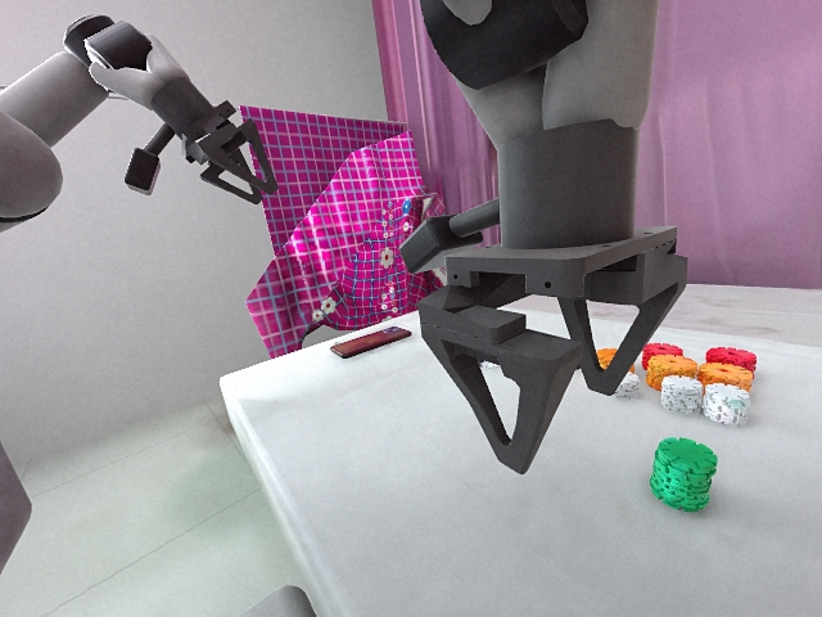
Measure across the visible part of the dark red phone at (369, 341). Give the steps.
True size ≈ 16.2 cm
Endpoints: (335, 353), (405, 330)
Size in pixels = sqrt((405 - 335)^2 + (353 - 330)^2) = 74 px
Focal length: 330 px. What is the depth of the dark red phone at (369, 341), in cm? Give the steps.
Distance from the camera = focal length * true size / size in pixels = 330 * 16.2 / 74 = 72.2 cm
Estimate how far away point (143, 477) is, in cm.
111.4
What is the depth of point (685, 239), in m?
0.78
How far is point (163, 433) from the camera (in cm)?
137.6
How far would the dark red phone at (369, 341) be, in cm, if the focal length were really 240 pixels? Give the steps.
Distance from the camera = focal length * true size / size in pixels = 240 * 16.2 / 74 = 52.5 cm
